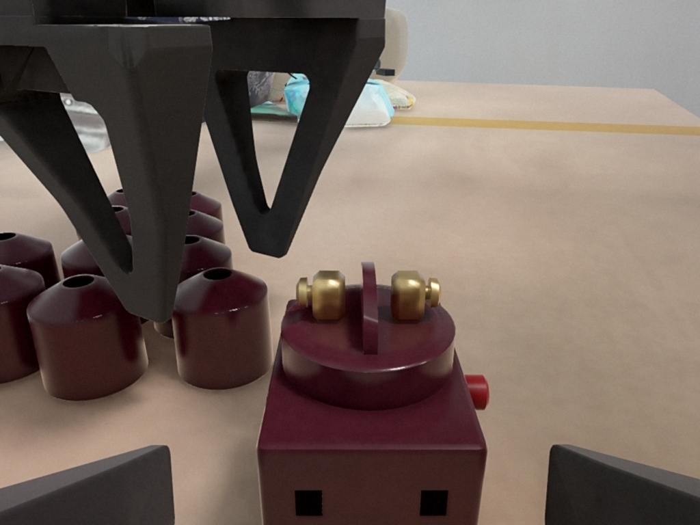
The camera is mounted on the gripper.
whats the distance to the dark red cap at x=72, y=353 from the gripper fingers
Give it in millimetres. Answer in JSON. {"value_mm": 108}
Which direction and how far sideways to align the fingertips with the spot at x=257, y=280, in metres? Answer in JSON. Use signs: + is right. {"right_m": -0.031}
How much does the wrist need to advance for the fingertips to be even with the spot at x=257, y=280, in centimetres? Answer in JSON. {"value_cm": 9.4}
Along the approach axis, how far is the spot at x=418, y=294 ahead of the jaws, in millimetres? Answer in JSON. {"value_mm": 14}
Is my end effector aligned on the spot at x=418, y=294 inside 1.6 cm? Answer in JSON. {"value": false}
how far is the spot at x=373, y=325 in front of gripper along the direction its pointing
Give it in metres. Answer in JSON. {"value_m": 0.006}
